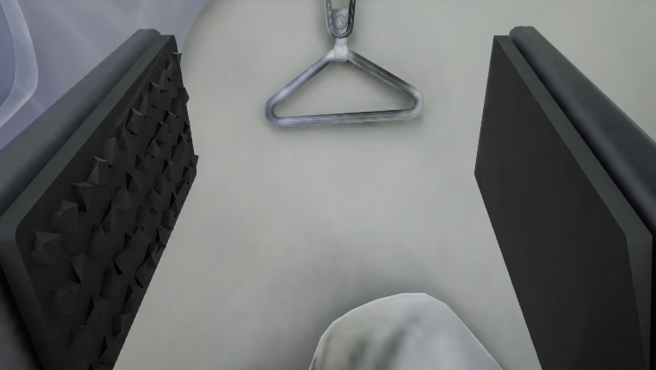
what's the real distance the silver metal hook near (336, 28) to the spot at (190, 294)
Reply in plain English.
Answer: The spot at (190, 294) lies at a distance from the silver metal hook near (336, 28) of about 0.095 m.
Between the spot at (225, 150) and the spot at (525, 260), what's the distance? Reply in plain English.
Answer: The distance of the spot at (225, 150) from the spot at (525, 260) is about 0.124 m.
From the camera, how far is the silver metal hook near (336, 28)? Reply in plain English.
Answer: Looking through the camera, the silver metal hook near (336, 28) is about 0.168 m away.
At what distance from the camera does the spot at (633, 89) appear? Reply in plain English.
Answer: In this image, the depth of the spot at (633, 89) is roughly 0.177 m.
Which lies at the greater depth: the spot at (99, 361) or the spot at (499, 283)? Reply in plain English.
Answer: Of the spot at (99, 361) and the spot at (499, 283), the one farther from the camera is the spot at (499, 283).
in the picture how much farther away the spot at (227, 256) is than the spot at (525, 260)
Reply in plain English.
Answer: The spot at (227, 256) is more remote from the camera than the spot at (525, 260) by 0.114 m.
